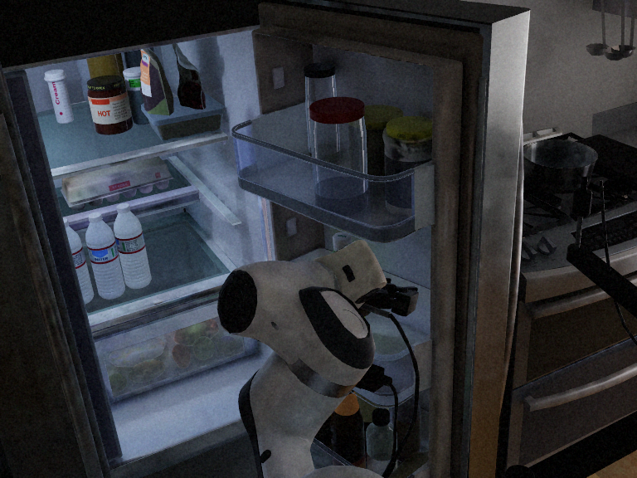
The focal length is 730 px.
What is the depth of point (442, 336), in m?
1.120
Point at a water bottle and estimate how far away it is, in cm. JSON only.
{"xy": [104, 275], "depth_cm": 163.1}
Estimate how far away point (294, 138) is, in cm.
126.8
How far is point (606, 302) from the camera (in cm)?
222.0
